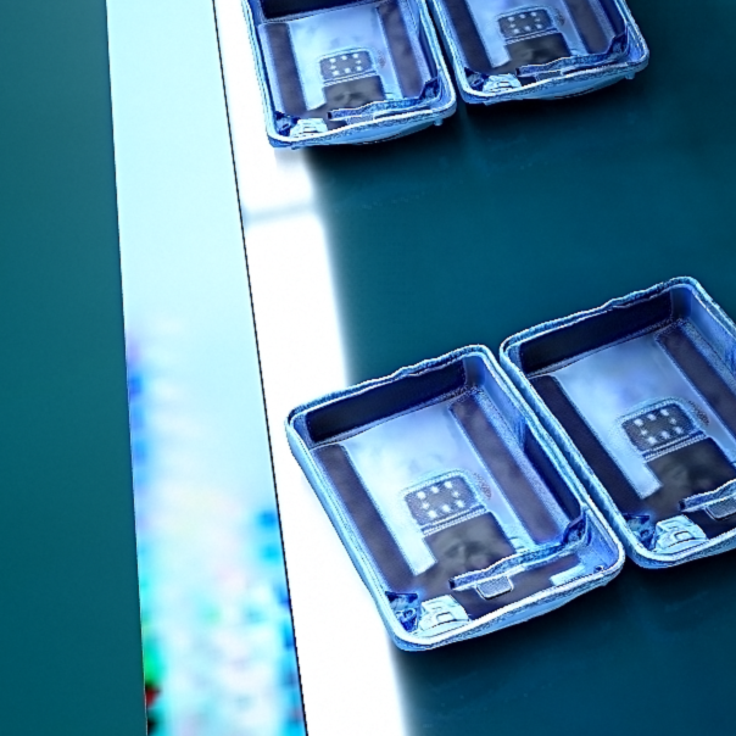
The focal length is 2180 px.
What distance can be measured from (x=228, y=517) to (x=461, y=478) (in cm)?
6.6

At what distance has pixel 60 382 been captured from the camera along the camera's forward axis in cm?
67.1

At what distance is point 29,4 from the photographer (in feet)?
2.761

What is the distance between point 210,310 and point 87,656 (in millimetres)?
139

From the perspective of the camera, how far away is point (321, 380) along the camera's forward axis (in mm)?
659

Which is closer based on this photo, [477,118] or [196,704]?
[196,704]

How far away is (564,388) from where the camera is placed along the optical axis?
2.087 ft

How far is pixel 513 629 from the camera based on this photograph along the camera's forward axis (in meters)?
0.575

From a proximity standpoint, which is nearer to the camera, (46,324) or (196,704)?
(196,704)

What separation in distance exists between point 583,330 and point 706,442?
0.054 metres

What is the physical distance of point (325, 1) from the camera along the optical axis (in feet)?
2.644

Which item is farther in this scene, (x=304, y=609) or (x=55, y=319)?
(x=55, y=319)

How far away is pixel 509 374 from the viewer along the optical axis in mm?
626

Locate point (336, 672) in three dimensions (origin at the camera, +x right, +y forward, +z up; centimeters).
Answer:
(-0.8, 57.2, -8.0)

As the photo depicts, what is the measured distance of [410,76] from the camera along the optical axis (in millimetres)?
768

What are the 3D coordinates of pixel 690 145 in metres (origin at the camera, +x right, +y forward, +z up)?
(0.106, 0.720, 0.073)

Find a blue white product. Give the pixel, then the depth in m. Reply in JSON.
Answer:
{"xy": [305, 55], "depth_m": 0.788}

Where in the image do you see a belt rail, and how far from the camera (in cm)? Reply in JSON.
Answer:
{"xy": [230, 630], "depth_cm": 58.0}

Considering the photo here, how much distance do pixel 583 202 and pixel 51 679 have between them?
241mm
